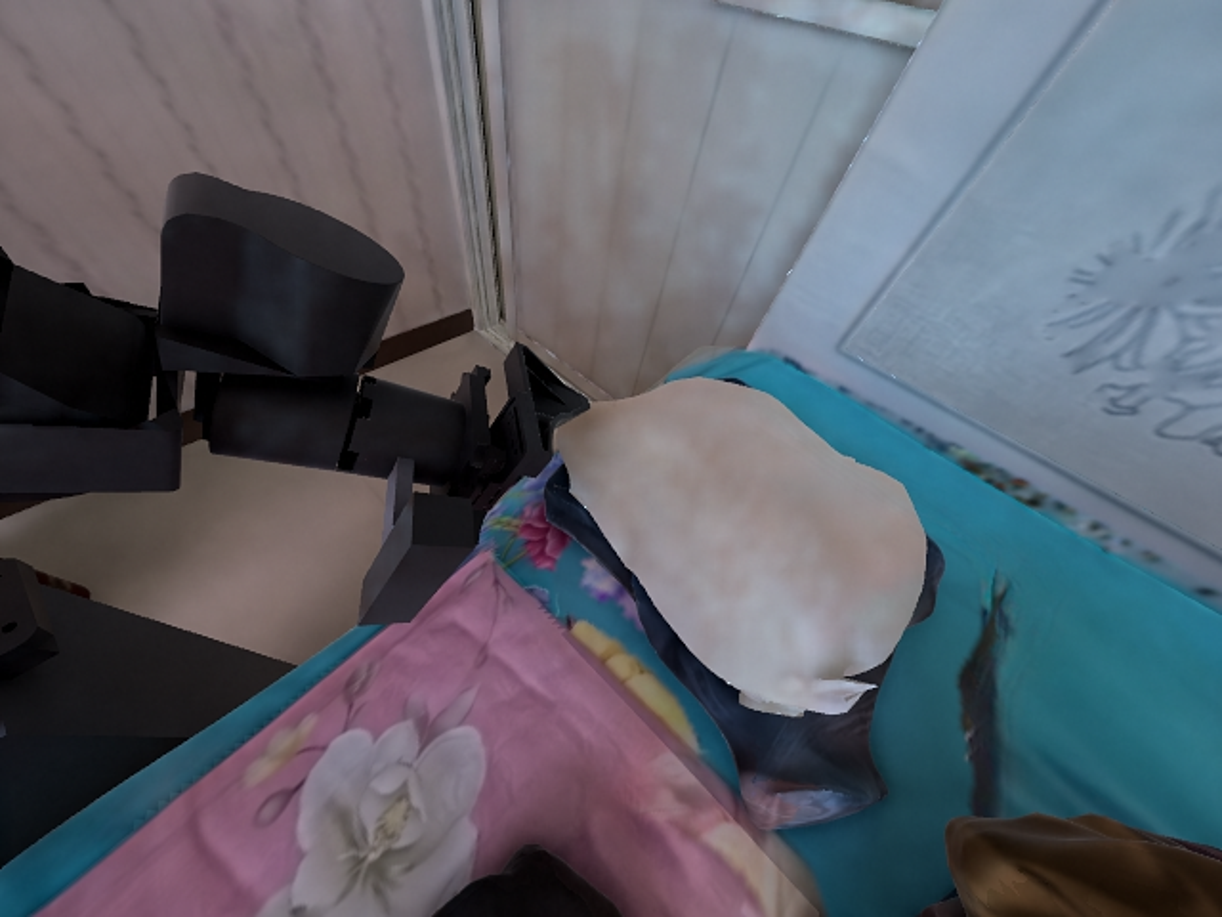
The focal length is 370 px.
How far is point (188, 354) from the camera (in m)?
0.134
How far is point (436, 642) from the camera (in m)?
0.249
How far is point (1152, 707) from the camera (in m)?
0.300
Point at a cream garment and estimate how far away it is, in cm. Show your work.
Pixel: (722, 476)
Edges: (654, 389), (875, 666)
Apparent span = √((875 - 654)² + (666 - 389)²) = 354 px
True span ≈ 23.7 cm
Distance = focal length × true span / apparent span = 370 × 23.7 / 354 = 24.8 cm
